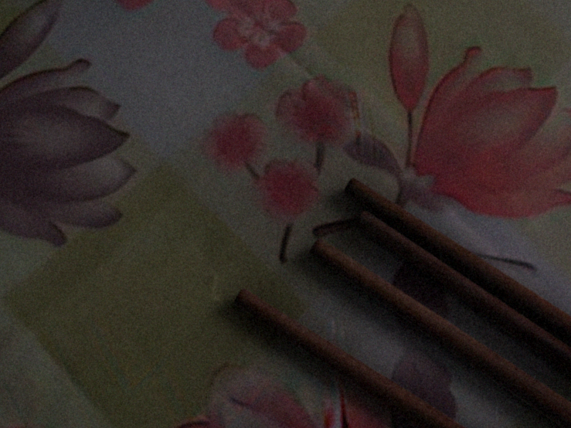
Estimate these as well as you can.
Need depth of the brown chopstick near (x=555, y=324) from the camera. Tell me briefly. Looks like 0.235 m.
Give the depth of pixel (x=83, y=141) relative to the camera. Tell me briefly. The camera is 0.256 m from pixel (x=83, y=141).
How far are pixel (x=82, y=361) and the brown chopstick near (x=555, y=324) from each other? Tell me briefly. Estimated: 0.128 m.
